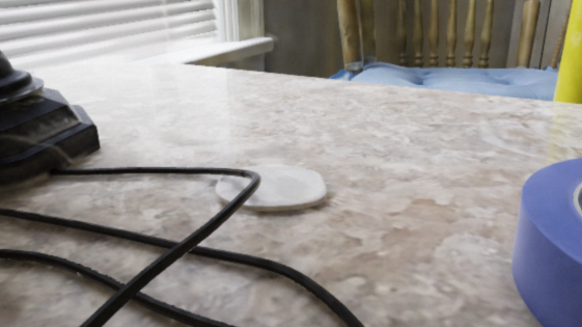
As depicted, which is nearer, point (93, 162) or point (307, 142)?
point (93, 162)

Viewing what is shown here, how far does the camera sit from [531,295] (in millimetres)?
138

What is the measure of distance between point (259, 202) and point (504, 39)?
64.56 inches

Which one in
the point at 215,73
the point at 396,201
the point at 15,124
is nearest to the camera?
the point at 396,201

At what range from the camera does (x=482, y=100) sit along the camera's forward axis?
35.5 centimetres

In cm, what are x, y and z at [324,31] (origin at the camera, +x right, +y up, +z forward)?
(8.5, 33.7, 123.0)

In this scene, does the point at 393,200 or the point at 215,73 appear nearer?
the point at 393,200

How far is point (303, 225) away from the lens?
0.189 meters

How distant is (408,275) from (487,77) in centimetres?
85.0

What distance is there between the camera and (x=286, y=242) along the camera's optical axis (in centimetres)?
17.8

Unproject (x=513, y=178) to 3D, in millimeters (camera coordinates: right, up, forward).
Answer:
(103, -7, 227)

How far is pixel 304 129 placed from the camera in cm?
30.0

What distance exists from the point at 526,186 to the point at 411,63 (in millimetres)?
1723

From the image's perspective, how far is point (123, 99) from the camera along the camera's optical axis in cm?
37.9

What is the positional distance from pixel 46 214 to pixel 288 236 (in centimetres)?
10.3

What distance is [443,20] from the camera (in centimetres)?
168.5

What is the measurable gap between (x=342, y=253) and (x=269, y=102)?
209mm

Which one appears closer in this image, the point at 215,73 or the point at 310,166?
the point at 310,166

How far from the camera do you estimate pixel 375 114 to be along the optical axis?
32.6cm

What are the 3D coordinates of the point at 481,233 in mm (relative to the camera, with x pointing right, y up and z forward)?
(71, -26, 182)

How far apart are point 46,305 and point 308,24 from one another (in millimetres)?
1082

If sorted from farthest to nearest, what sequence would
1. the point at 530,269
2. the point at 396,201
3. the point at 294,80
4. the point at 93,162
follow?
the point at 294,80 → the point at 93,162 → the point at 396,201 → the point at 530,269

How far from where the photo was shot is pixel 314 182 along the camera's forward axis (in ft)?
0.712
